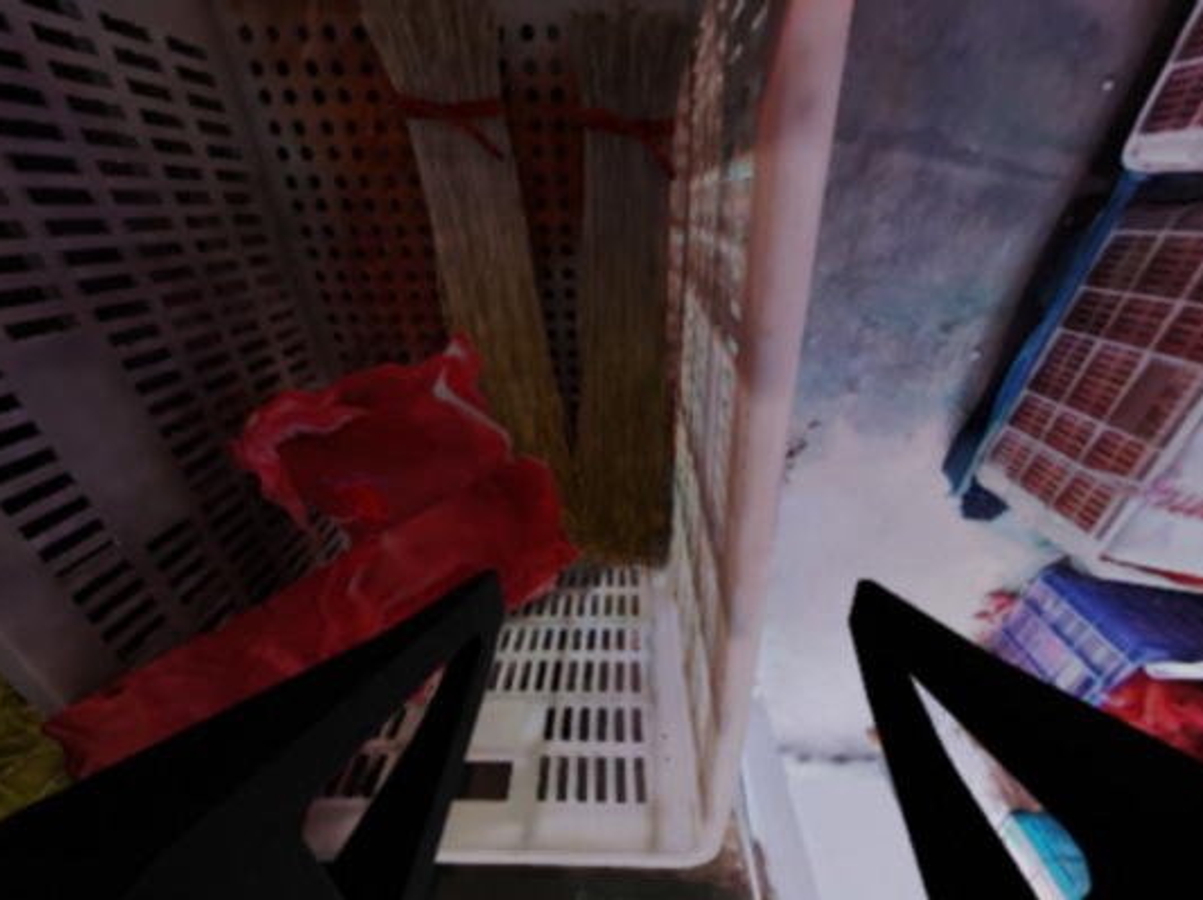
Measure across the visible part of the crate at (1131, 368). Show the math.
True size ≈ 64.8 cm
Edges: (1112, 579), (1199, 196)
Size in pixels = √((1199 - 1112)² + (579 - 196)²) = 393 px
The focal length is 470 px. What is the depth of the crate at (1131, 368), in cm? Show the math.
Distance from the camera = focal length × true size / size in pixels = 470 × 64.8 / 393 = 77.5 cm
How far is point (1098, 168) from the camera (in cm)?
91.6
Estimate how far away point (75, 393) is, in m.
0.282
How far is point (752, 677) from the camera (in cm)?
25.2
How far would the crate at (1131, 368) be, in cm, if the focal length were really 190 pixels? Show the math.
Distance from the camera = focal length × true size / size in pixels = 190 × 64.8 / 393 = 31.3 cm
